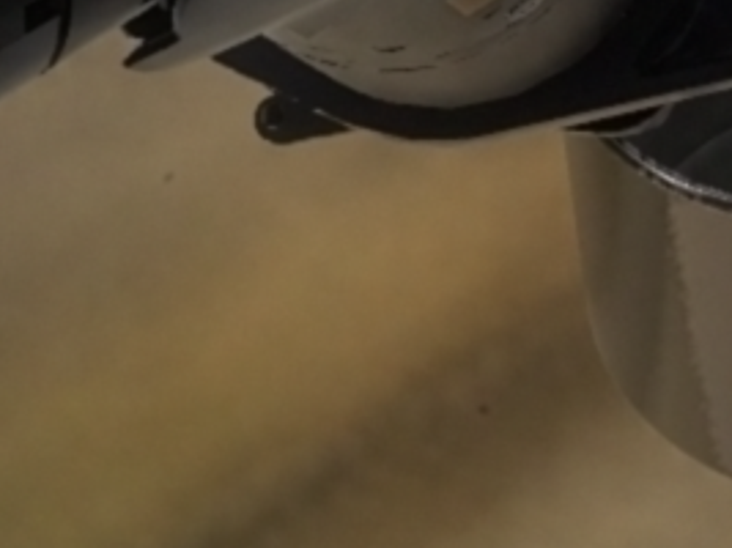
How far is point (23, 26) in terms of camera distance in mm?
507

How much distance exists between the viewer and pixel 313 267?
2.796 feet

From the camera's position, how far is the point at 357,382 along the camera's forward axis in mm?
879

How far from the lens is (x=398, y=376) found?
88.5 cm

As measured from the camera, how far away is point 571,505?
88.0cm

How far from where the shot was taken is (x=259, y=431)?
0.870 m

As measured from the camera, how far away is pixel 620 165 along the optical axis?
743 millimetres

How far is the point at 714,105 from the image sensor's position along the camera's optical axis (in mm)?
831

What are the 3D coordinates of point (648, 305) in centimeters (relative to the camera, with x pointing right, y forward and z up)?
(4.0, 76.9, -0.4)

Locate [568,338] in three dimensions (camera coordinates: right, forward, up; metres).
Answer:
(0.033, 0.899, -0.011)

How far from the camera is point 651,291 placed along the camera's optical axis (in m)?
0.765
